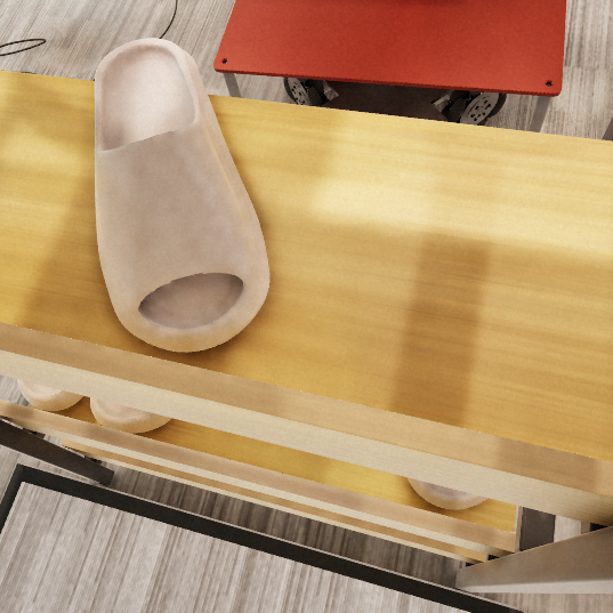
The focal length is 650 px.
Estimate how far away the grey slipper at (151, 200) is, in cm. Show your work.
Actual span: about 10.1 cm
Endpoints: (96, 216), (239, 175)
Span in the image = sqrt((239 - 96)^2 + (216 - 175)^2) = 149 px
Distance = focal length * actual span / span in the image = 650 * 10.1 / 149 = 44.1 cm
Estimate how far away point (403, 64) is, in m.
1.047
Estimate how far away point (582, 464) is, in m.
0.283
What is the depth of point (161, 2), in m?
1.592
